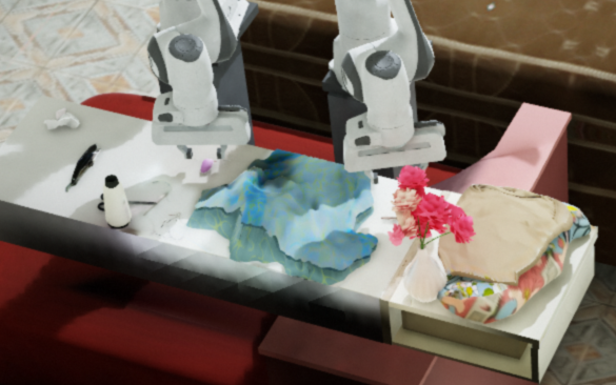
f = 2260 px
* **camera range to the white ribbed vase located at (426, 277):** 4.3 m
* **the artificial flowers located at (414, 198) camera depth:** 4.2 m
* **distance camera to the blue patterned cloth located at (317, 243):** 4.4 m
